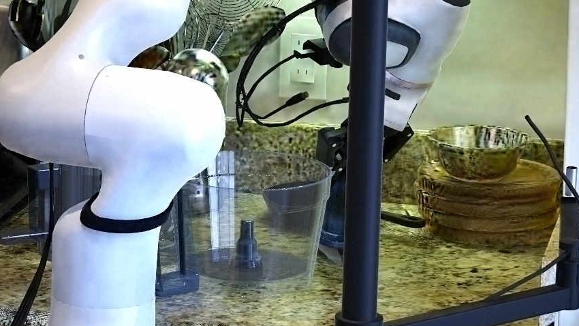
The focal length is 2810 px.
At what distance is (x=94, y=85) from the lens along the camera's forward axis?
2.901 metres

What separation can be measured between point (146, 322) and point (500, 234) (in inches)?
33.34

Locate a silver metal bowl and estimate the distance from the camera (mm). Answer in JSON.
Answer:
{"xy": [483, 159], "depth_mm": 3685}

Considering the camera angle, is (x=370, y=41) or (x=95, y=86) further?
(x=95, y=86)

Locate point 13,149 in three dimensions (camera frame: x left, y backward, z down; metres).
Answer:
(0.290, -2.959, -0.014)

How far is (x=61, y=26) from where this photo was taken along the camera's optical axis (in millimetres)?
3070

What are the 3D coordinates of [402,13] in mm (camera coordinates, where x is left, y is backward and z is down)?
(-136, -3387, -179)

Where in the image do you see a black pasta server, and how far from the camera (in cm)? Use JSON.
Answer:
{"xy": [26, 28], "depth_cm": 374.4}

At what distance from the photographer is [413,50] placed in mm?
3413

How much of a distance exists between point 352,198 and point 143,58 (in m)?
1.276

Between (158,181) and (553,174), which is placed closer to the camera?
(158,181)

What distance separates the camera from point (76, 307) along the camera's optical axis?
2.938 m

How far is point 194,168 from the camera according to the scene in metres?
2.893

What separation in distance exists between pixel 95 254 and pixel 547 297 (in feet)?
1.667

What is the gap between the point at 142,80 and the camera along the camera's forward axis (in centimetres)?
289.2

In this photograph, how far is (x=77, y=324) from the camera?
9.642 ft

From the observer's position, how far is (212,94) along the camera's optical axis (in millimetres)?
2899

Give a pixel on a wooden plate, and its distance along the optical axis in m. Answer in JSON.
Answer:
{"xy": [496, 221], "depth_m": 3.682}

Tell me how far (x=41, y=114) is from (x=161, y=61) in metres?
0.823
